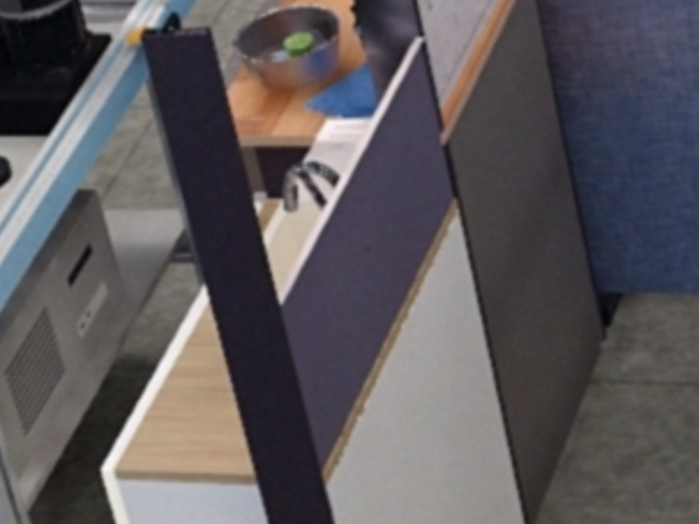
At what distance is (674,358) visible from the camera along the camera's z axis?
3673 millimetres

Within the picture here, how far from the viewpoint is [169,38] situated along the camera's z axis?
2614mm

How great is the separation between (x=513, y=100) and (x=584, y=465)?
434 millimetres

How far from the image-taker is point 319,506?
2.869 meters

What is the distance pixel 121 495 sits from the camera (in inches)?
116.23

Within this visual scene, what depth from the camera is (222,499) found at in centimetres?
291.7

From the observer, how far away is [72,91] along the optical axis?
3400 millimetres

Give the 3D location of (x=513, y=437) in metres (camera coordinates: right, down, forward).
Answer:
(0.174, 0.187, 3.396)

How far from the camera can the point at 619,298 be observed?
149.00 inches

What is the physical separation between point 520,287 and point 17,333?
0.541m

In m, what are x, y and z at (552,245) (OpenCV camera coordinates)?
(0.225, -0.018, 3.526)

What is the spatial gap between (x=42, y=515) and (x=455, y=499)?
2.099 ft

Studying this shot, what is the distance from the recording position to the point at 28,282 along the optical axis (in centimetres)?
342.9

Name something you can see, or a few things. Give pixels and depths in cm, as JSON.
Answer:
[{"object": "silver metal container", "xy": [266, 35], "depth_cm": 335.4}]
